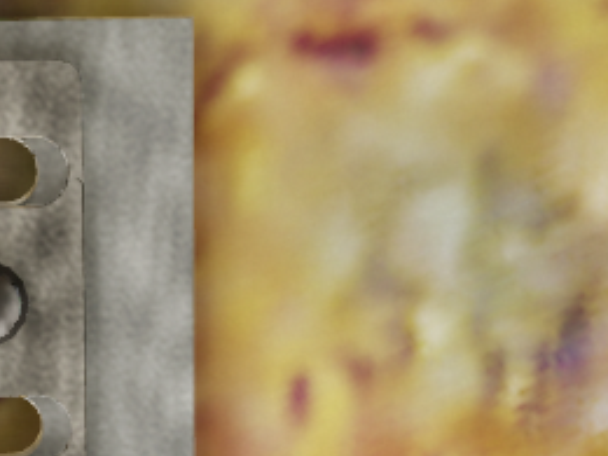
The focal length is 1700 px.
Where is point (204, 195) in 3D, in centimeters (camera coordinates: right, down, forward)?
(-1.0, -0.3, 17.3)

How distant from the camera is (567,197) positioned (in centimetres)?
17.7

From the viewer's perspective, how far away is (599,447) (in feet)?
0.593

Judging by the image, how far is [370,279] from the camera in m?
0.176

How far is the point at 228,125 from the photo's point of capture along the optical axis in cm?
17.2

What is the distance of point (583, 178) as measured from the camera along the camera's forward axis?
0.177m

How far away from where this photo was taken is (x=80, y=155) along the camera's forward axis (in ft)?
0.546

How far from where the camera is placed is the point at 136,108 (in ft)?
0.551

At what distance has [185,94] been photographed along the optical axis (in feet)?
0.553

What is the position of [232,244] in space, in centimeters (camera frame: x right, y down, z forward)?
(-0.7, 0.2, 17.4)

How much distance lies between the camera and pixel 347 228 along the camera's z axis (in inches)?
6.89
